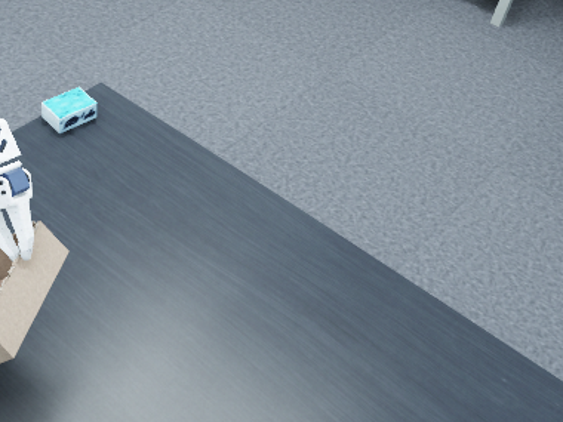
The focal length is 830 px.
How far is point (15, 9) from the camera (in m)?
2.275
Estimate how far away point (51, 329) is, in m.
1.054
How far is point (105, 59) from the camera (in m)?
2.168
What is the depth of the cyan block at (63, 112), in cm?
130.2
